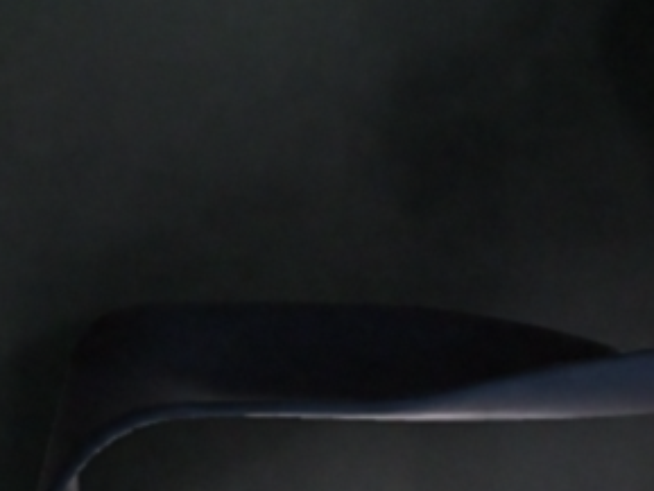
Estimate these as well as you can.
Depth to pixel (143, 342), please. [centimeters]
approx. 9.5 cm
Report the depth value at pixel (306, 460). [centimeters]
approx. 10.9 cm
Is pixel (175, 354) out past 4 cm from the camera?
yes
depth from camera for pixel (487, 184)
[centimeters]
approx. 10.7 cm
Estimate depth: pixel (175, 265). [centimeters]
approx. 10.1 cm
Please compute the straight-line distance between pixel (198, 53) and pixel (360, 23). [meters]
approx. 0.011 m
